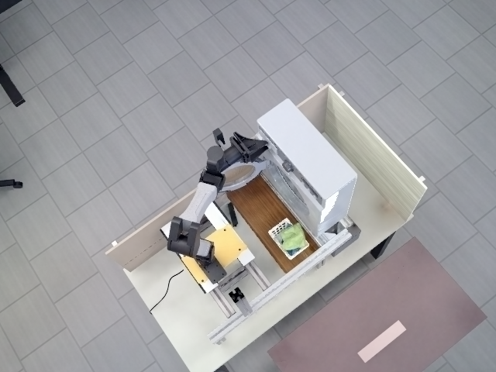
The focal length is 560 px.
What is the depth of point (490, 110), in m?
3.352
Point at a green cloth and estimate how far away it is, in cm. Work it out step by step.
Pixel: (297, 239)
Endpoints: (290, 227), (295, 248)
Apparent span = √((295 - 290)² + (248 - 227)²) = 22 px
Actual span ≈ 8.8 cm
Depth = focal length · actual span / apparent span = 560 · 8.8 / 22 = 224.0 cm
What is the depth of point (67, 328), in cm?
312.0
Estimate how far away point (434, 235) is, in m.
3.122
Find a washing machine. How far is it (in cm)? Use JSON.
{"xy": [291, 127], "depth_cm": 193.9}
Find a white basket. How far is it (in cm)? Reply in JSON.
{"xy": [276, 239], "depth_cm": 227.7}
